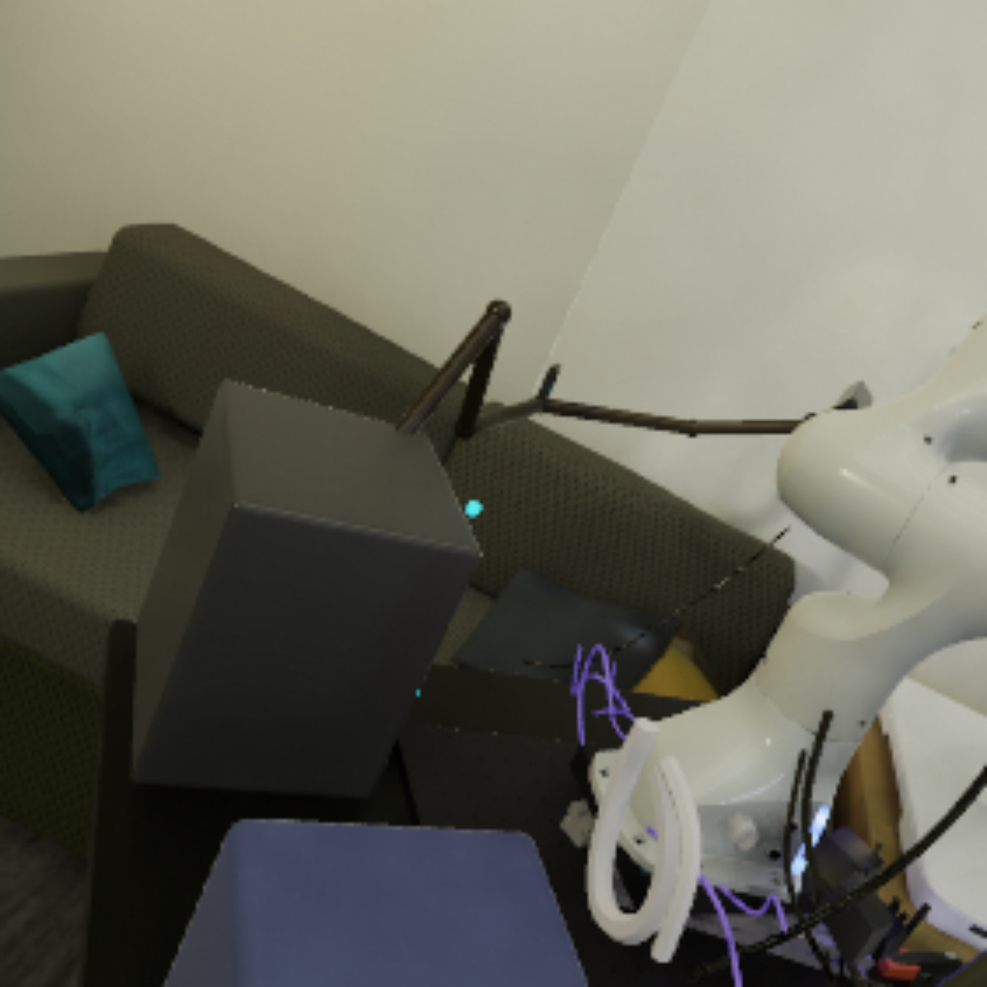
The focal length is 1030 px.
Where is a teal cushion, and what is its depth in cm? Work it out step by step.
Location: (36, 397)
Endpoints: (41, 357), (104, 496)
Span in the image = √((104 − 41)² + (496 − 357)²) = 153 px
Physical span ≈ 23.5 cm
Depth = focal length × physical span / span in the image = 1030 × 23.5 / 153 = 158.2 cm
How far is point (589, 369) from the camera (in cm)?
195.5
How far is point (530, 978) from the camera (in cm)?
57.5
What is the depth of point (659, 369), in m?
1.935
